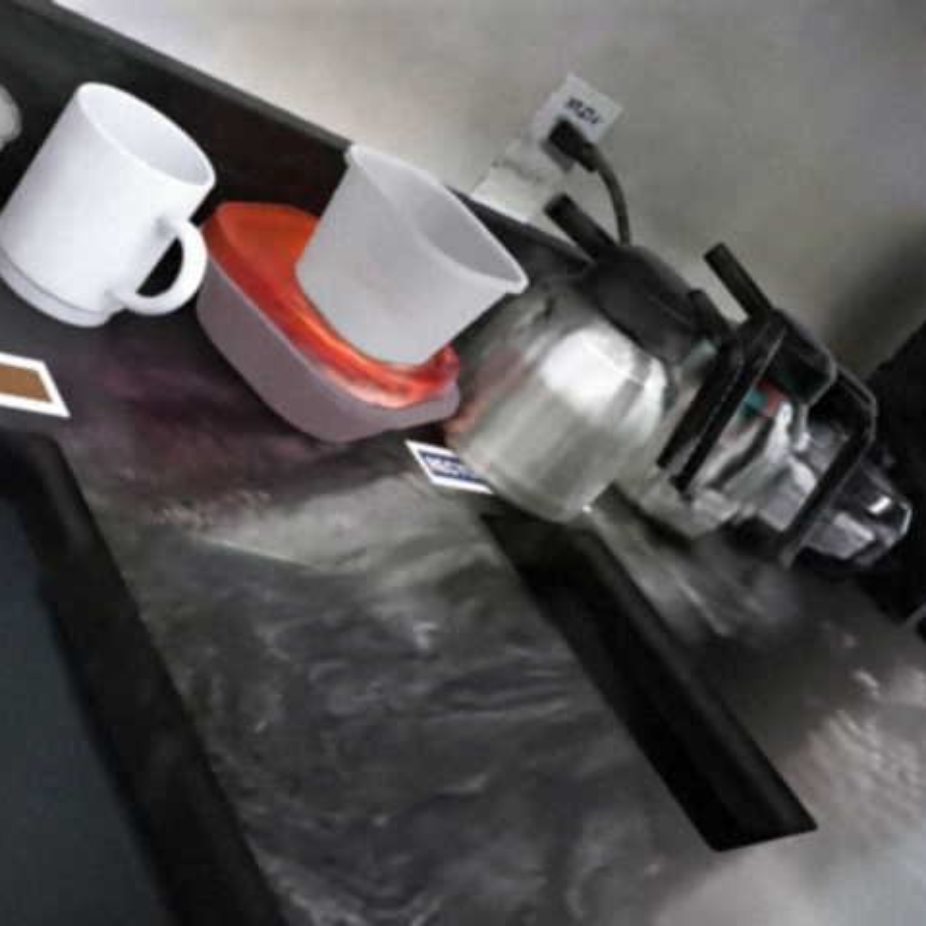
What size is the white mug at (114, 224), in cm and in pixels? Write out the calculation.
Real size ≈ 11.4 cm
Edges: (57, 317), (176, 125)
Size in pixels = √((176 − 57)² + (317 − 125)²) = 226 px
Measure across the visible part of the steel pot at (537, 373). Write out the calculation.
Real size ≈ 17.5 cm
Edges: (513, 506), (660, 258)
Size in pixels = √((660 − 513)² + (506 − 258)²) = 288 px
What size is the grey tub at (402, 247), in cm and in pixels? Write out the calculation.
Real size ≈ 10.2 cm
Edges: (333, 196), (459, 332)
Size in pixels = √((459 − 333)² + (332 − 196)²) = 185 px
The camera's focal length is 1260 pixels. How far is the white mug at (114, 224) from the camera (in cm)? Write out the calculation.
Depth = focal length × real size / size in pixels = 1260 × 11.4 / 226 = 63.6 cm
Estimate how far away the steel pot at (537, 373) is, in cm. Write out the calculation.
Depth = focal length × real size / size in pixels = 1260 × 17.5 / 288 = 76.6 cm
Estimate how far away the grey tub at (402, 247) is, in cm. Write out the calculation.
Depth = focal length × real size / size in pixels = 1260 × 10.2 / 185 = 69.5 cm
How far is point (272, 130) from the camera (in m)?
0.715
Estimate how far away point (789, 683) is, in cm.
87.6
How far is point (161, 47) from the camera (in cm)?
66.2
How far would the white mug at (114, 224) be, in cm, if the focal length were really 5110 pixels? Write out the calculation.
Depth = focal length × real size / size in pixels = 5110 × 11.4 / 226 = 257.8 cm
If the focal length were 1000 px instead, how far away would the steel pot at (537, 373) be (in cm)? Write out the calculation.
Depth = focal length × real size / size in pixels = 1000 × 17.5 / 288 = 60.8 cm
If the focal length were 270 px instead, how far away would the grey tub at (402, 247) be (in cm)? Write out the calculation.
Depth = focal length × real size / size in pixels = 270 × 10.2 / 185 = 14.9 cm
